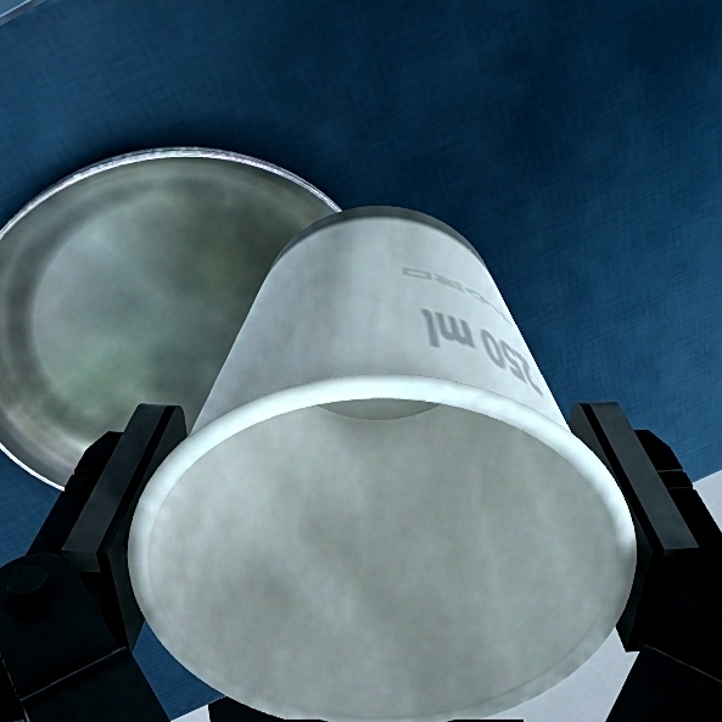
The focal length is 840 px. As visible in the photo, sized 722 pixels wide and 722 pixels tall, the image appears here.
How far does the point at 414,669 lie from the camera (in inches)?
5.99

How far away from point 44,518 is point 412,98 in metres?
0.21

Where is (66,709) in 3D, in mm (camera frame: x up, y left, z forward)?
(-37, 31, 90)

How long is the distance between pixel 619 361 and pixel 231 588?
250 millimetres

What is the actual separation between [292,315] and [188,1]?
0.469 ft

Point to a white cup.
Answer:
(330, 513)

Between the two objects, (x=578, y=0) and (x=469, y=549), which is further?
(x=578, y=0)

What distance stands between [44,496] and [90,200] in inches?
4.90

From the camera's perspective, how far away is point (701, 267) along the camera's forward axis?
13.45 inches

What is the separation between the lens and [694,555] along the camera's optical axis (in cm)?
11.8

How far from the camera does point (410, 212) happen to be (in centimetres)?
17.5

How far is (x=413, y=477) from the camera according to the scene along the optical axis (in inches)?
7.32

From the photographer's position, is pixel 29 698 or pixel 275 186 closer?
pixel 29 698

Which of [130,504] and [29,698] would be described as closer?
[29,698]

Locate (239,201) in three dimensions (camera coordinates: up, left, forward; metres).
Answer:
(0.050, 0.038, 0.265)

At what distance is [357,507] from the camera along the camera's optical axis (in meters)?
0.18

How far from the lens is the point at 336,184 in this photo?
0.914ft

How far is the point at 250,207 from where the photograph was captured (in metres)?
0.27
